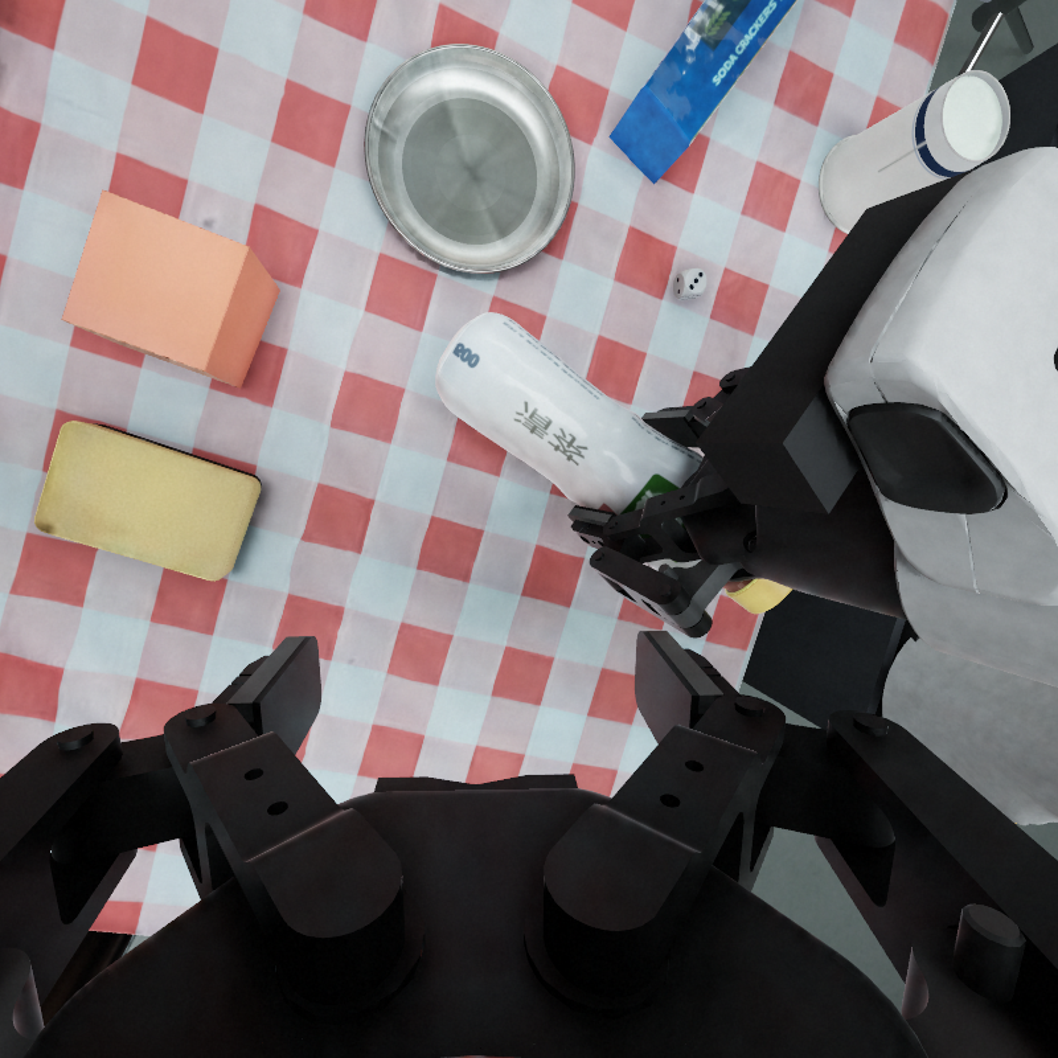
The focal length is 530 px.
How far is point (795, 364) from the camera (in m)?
0.132
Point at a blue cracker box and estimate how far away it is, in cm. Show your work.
Location: (709, 77)
Opposite edges: (668, 50), (727, 93)
Span in pixels = √((727 − 668)² + (93 − 50)²) = 73 px
Real span ≈ 4.5 cm
Distance = focal length × real span ÷ span in pixels = 530 × 4.5 ÷ 73 = 32.7 cm
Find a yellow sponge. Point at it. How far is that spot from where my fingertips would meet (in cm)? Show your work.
Where the fingertips would meet: pixel (478, 659), depth ≈ 15.0 cm
Yellow sponge: pixel (126, 509), depth ≈ 31.8 cm
Ahead = object depth − fingertip depth = 31.8 − 15.0 = 16.8 cm
Right of the fingertips ≈ -21.3 cm
Down from the fingertips ≈ -4.7 cm
Straight-line distance = √(ahead² + right² + down²) = √(16.8² + (-21.3)² + (-4.7)²) = 27.5 cm
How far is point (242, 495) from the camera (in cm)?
33.0
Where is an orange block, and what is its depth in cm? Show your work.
Location: (151, 275)
Opposite edges: (146, 354), (196, 226)
Span in pixels = √((196 − 146)² + (354 − 226)²) = 137 px
Real span ≈ 7.1 cm
Distance = focal length × real span ÷ span in pixels = 530 × 7.1 ÷ 137 = 27.5 cm
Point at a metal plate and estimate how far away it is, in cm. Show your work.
Location: (496, 201)
Opposite edges: (378, 204), (561, 113)
Span in pixels = √((561 − 378)² + (204 − 113)²) = 204 px
Real span ≈ 13.8 cm
Distance = focal length × real span ÷ span in pixels = 530 × 13.8 ÷ 204 = 35.9 cm
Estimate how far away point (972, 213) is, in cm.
10.7
